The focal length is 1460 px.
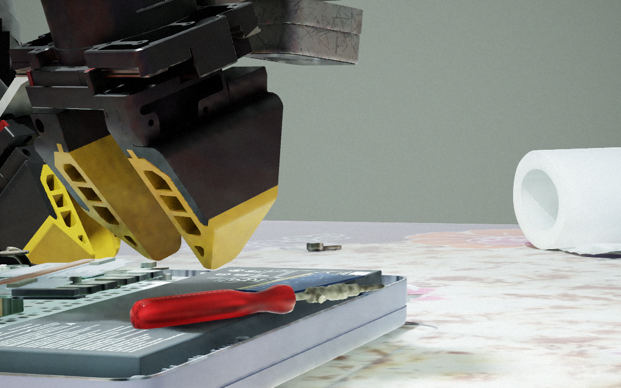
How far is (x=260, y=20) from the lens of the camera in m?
0.594

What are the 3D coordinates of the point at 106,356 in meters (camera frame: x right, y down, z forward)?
(-0.071, 0.057, 0.508)

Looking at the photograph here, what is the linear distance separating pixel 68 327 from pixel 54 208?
0.283 metres

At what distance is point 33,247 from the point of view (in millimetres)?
849

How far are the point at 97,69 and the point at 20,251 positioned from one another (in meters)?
0.271

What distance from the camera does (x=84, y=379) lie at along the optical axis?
49.1 centimetres

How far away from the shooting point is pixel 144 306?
56.4 cm

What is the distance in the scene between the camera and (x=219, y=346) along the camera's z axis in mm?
564

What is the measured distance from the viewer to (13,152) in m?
0.851

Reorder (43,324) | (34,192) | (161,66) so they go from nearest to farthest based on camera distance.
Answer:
1. (161,66)
2. (43,324)
3. (34,192)

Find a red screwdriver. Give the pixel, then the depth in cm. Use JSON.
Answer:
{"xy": [219, 308], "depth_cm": 58.2}

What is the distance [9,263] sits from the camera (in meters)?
1.079

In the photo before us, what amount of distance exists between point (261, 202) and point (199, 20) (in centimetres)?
7.4

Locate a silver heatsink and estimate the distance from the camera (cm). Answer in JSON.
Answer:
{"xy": [37, 276], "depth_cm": 68.1}

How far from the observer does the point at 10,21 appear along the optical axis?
106.1 cm

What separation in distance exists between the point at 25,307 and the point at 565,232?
0.520 metres

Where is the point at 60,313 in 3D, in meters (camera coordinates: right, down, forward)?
(-0.105, 0.050, 0.614)

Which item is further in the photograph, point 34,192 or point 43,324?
point 34,192

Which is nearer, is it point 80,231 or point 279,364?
point 279,364
